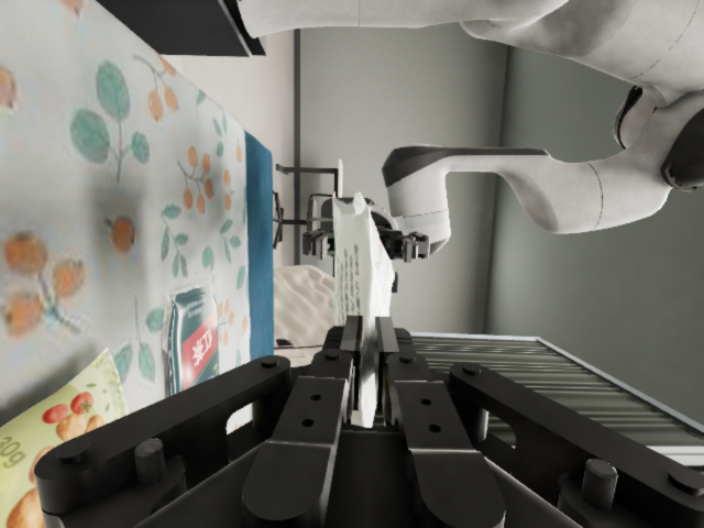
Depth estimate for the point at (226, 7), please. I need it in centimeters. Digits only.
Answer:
42.3
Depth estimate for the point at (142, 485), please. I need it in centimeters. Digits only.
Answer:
7.2
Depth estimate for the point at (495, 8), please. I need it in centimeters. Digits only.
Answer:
40.4
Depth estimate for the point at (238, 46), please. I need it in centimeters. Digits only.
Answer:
49.3
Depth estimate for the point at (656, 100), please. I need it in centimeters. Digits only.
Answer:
50.3
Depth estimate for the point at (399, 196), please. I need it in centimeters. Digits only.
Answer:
57.8
